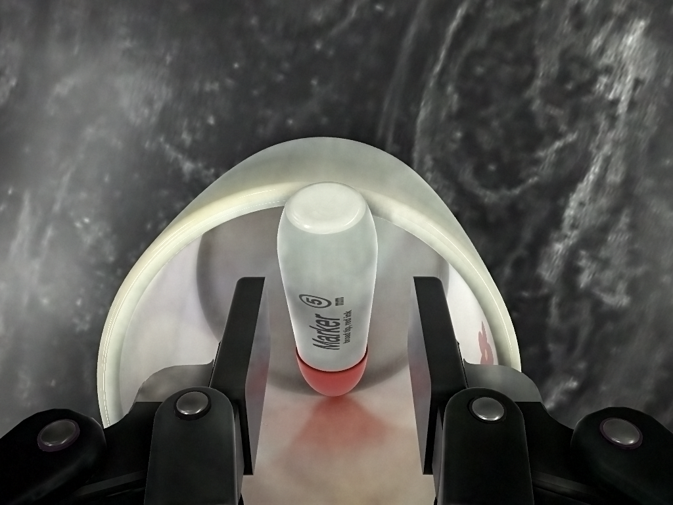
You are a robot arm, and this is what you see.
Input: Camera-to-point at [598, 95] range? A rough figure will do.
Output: 8 inches
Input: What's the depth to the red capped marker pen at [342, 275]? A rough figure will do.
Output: 5 inches
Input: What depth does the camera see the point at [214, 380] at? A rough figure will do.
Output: 4 inches
